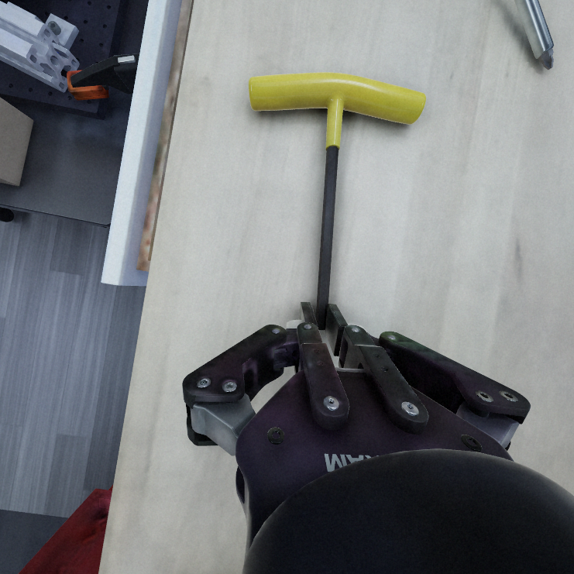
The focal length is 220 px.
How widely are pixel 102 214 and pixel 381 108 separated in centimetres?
34.7

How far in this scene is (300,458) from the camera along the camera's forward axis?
0.061 meters

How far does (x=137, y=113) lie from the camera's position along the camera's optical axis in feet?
0.729

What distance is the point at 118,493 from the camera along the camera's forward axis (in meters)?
0.168

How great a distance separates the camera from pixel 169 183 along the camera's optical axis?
6.79 inches

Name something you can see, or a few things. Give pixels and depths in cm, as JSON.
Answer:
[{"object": "yellow wrench", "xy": [350, 97], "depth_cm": 16.4}]

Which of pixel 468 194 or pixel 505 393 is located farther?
pixel 468 194

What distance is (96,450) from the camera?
0.980 metres

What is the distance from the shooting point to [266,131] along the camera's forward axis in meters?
0.177

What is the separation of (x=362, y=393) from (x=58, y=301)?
1.381m

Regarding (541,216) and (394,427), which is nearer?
(394,427)

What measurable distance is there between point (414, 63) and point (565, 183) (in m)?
0.157

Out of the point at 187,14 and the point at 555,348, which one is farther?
the point at 187,14

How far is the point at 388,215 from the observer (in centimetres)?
18.1

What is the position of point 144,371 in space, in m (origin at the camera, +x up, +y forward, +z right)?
(-0.065, 0.170, -0.110)

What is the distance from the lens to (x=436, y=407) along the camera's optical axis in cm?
8.2

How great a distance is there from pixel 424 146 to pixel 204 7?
0.206 m

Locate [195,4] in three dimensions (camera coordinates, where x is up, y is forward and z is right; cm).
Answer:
(22.1, 17.5, -7.2)
